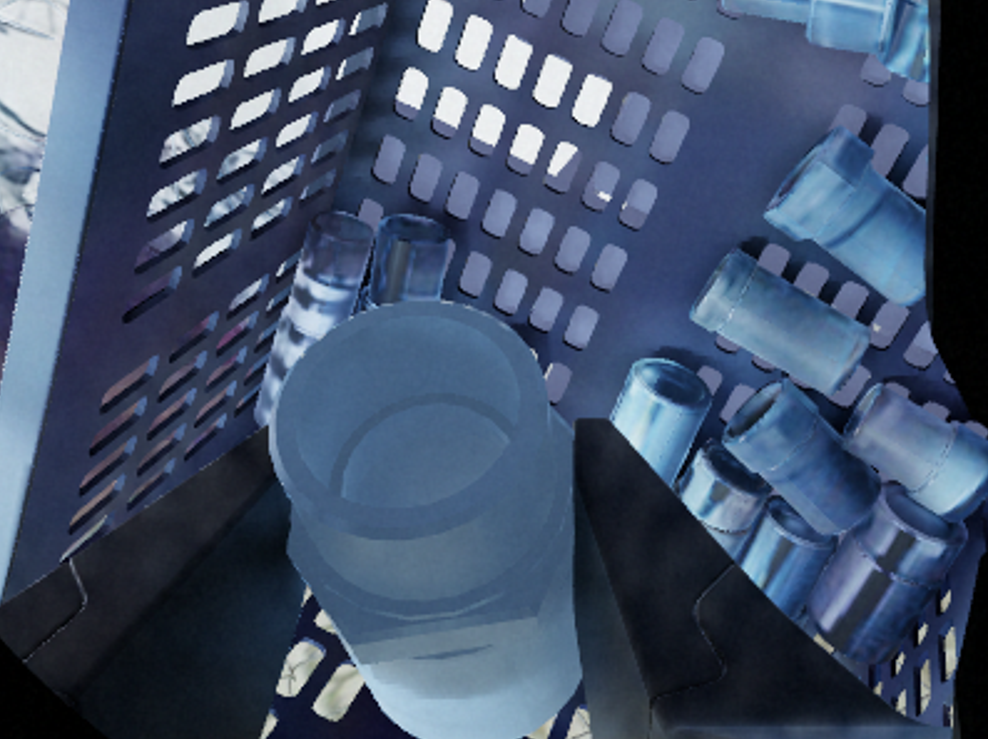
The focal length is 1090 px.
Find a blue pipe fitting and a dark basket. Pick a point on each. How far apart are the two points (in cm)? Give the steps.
Blue pipe fitting: pixel (439, 576), depth ≈ 10.0 cm
Dark basket: pixel (78, 322), depth ≈ 28.7 cm
Offset in the image plane ≈ 11.8 cm
Depth offset = 28.7 - 10.0 = 18.7 cm
Straight-line distance = √(offset in the image plane² + depth offset²) = √(11.8² + 18.7²) = 22.1 cm
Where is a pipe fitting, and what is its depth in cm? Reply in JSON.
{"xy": [820, 202], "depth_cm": 35.6}
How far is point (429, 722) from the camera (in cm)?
12.8
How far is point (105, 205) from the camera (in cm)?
27.2
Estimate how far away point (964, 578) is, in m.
0.398
